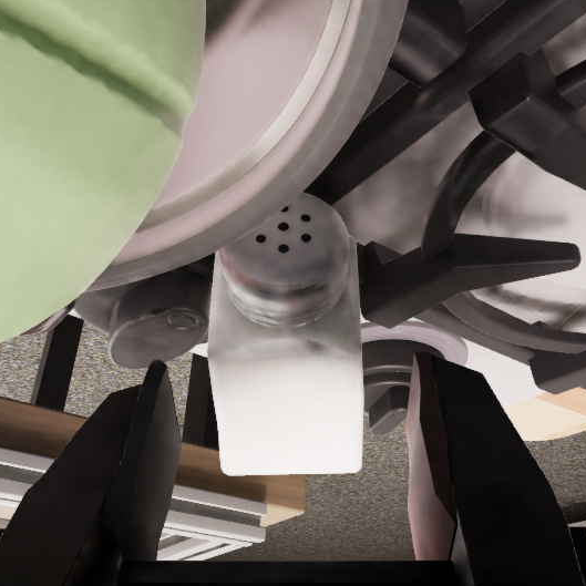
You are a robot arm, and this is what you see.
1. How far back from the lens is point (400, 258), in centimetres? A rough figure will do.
Roughly 16 centimetres.
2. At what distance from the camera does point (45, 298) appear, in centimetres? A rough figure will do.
I'd estimate 5 centimetres.
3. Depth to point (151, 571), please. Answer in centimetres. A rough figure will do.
Looks like 10 centimetres.
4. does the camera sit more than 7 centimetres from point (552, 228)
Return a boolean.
True
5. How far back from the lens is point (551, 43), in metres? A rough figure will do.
Depth: 0.12 metres.
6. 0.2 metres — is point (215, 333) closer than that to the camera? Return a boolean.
True
